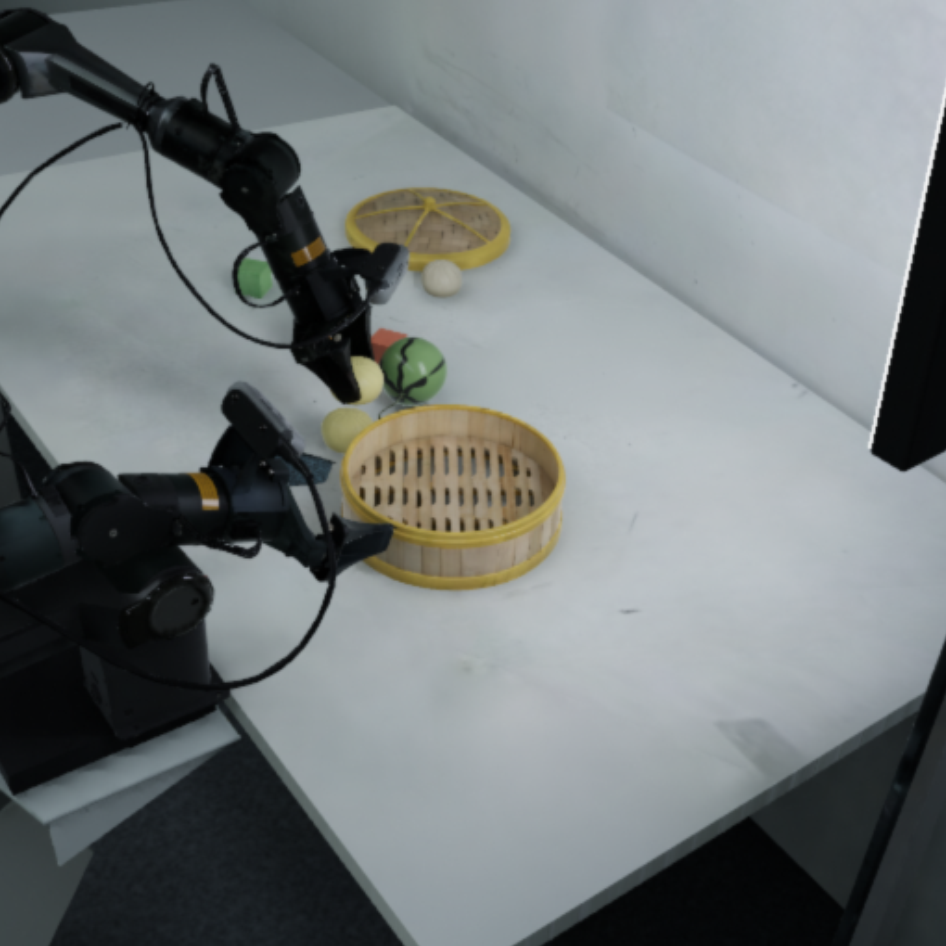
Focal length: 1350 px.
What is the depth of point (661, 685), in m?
1.22
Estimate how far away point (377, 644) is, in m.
1.22
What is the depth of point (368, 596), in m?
1.27
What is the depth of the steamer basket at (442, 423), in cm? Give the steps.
Actual size ≈ 21.2 cm
Opposite edges: (341, 497), (563, 497)
Size in pixels = 563 - 341 = 222 px
Distance from the camera = focal length × actual size / size in pixels = 1350 × 21.2 / 222 = 128.9 cm
